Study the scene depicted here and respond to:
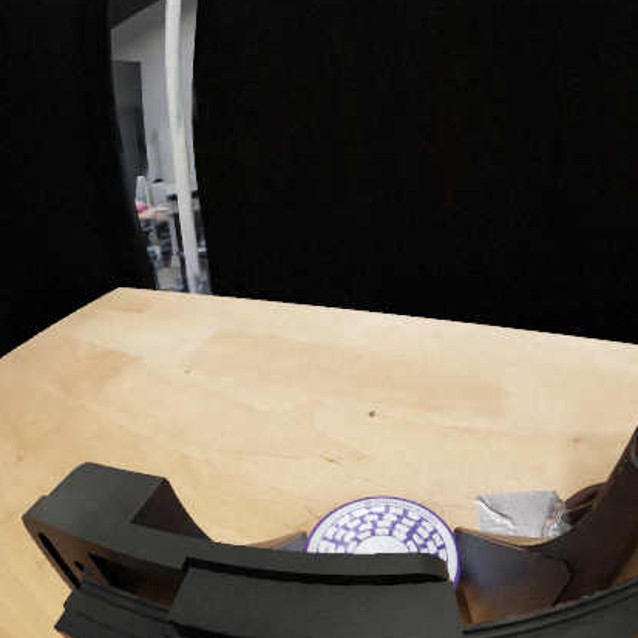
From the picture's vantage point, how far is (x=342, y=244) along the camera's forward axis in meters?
0.62

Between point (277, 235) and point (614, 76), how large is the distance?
66.7 cm

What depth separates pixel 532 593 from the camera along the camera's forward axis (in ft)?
0.18

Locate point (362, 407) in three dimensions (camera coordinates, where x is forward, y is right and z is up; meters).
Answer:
(0.231, 0.029, -0.059)

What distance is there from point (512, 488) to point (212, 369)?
0.24 meters

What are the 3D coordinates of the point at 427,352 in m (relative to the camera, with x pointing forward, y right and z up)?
(0.283, 0.090, -0.028)

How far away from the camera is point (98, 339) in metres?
0.35

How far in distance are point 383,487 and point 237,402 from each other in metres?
0.12

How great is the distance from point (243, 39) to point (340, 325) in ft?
1.64

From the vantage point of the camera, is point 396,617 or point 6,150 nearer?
point 396,617

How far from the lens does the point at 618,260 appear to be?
434 mm

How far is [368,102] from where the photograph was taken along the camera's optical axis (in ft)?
1.56

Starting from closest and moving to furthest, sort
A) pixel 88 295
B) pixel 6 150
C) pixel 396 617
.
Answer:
pixel 396 617
pixel 6 150
pixel 88 295

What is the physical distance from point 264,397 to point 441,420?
123 millimetres

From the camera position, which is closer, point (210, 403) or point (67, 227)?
point (210, 403)

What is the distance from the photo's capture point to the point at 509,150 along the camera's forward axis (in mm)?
410

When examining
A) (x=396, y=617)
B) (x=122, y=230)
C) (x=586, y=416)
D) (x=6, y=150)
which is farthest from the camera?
(x=122, y=230)

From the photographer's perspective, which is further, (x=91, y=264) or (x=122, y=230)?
(x=122, y=230)

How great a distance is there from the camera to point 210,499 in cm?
16.9

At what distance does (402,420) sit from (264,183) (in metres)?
0.53

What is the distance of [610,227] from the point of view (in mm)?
423

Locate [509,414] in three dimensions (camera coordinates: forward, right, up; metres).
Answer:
(0.205, 0.126, -0.064)

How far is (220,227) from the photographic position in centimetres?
67.5
